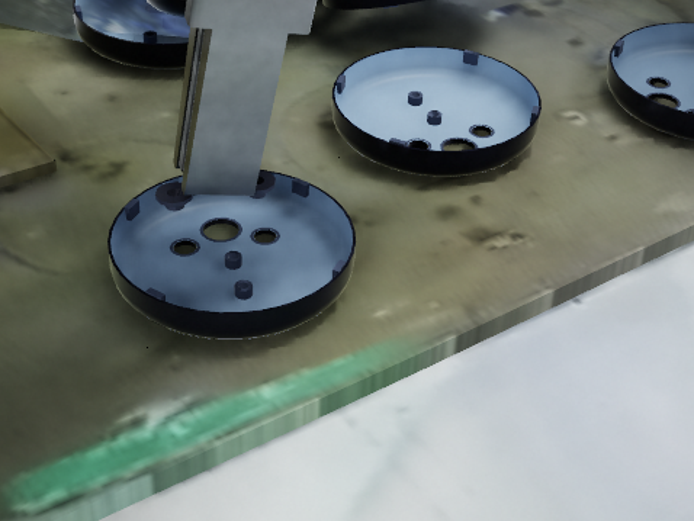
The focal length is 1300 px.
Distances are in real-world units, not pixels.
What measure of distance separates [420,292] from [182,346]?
0.066 metres

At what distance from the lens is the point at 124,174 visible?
1.273 feet

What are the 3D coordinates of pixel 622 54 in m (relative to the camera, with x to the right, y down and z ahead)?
(0.094, -0.071, 0.446)

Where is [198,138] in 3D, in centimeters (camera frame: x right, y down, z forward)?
(-3.7, -3.1, 32.6)

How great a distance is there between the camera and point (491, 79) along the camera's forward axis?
0.431 meters

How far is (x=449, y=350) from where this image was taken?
33.5 centimetres

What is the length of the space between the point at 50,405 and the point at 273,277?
0.070 m

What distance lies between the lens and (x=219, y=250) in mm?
355

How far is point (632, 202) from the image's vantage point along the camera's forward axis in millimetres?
385

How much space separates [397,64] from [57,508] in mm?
208

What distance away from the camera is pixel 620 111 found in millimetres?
428

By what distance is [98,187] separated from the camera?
1.254 ft

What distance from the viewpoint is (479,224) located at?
374 mm

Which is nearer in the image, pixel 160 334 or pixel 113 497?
pixel 113 497

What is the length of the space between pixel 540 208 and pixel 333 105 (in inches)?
2.86

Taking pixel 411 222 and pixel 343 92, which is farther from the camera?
pixel 343 92

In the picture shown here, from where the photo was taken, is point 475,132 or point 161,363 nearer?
point 161,363
